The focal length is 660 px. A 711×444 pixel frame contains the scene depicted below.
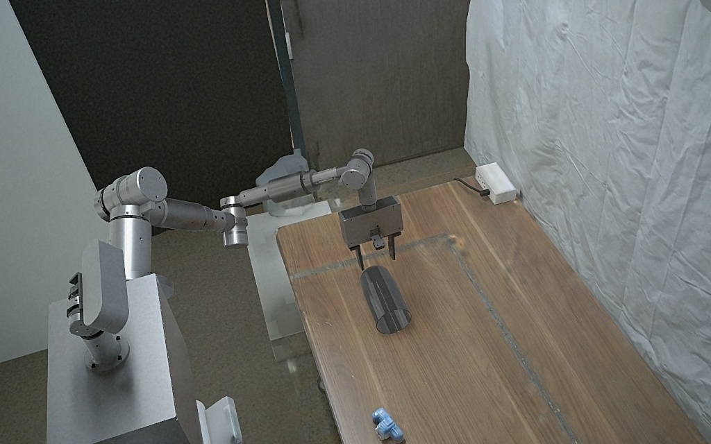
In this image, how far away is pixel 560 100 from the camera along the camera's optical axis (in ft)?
5.276

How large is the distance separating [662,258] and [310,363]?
5.256 ft

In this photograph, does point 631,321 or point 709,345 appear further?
point 631,321

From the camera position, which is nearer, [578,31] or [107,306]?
[107,306]

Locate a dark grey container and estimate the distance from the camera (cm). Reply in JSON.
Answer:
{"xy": [389, 317], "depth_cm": 173.0}

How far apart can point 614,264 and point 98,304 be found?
1.211 metres

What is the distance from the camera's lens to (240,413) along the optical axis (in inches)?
100.07

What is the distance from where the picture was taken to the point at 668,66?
1.235 meters

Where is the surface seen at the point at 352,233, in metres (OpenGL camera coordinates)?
(-0.008, -0.028, -1.609)

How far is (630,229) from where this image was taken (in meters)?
1.498

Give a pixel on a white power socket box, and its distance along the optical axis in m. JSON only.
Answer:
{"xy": [496, 179], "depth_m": 2.023}

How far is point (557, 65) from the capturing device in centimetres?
157.2

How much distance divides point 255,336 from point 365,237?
4.356ft

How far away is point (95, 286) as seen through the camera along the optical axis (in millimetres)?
899

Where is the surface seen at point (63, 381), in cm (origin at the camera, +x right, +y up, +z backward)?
(-44.0, -24.1, -99.5)

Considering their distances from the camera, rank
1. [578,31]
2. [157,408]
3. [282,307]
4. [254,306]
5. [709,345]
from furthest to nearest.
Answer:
1. [254,306]
2. [282,307]
3. [578,31]
4. [709,345]
5. [157,408]

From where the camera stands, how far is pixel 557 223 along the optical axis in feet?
6.056

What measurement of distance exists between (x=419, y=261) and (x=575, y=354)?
48.8 centimetres

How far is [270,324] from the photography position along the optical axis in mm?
2649
